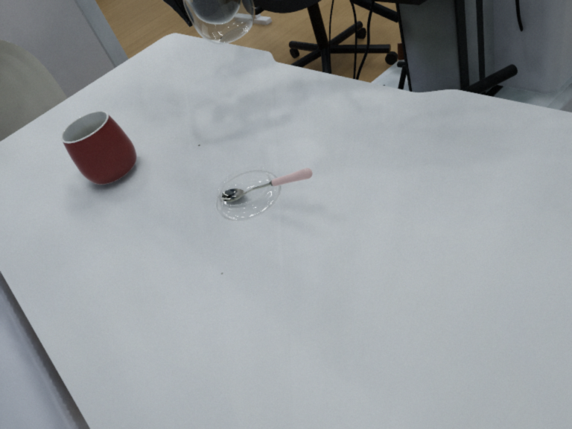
the spot at pixel (527, 243) camera depth: 18 inches.
measured depth of the spoon at (229, 194): 25 inches.
the red cup at (94, 150) distance from viewpoint: 28 inches.
sensor-to-spot at pixel (67, 169) distance: 34 inches.
depth reading for the spot at pixel (206, 234): 24 inches.
the spot at pixel (505, 145) distance from viewpoint: 22 inches.
the spot at pixel (123, 278) distance from viewpoint: 24 inches.
